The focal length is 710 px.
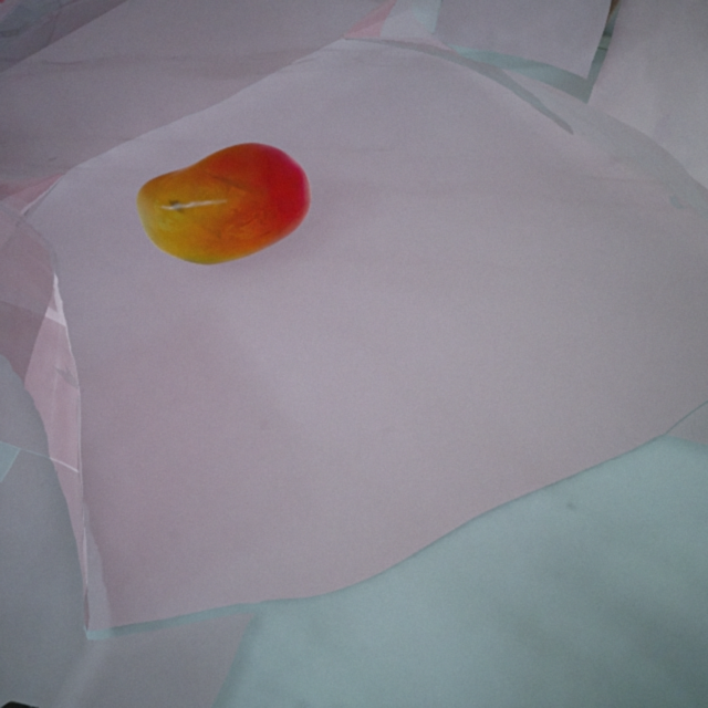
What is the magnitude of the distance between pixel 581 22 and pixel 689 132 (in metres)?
0.065

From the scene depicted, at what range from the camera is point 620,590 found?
203 millimetres

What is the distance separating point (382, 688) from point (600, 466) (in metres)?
0.097

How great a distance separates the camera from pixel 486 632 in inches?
8.06

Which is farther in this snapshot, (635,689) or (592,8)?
(592,8)

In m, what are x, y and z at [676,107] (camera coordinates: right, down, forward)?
(0.102, -0.078, 0.222)

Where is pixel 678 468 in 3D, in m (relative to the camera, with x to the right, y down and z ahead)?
(0.102, 0.036, 0.223)

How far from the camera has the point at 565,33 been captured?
26.0 centimetres

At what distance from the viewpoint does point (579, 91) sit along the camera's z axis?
1.212ft

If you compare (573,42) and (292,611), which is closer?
(292,611)

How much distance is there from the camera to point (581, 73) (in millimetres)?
254

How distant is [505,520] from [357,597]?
0.173 ft

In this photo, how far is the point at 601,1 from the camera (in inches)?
9.60

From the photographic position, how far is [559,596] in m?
0.206

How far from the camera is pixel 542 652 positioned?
19.8 cm

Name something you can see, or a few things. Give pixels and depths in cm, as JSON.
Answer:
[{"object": "yellow red mango", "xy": [195, 218], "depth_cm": 31.3}]
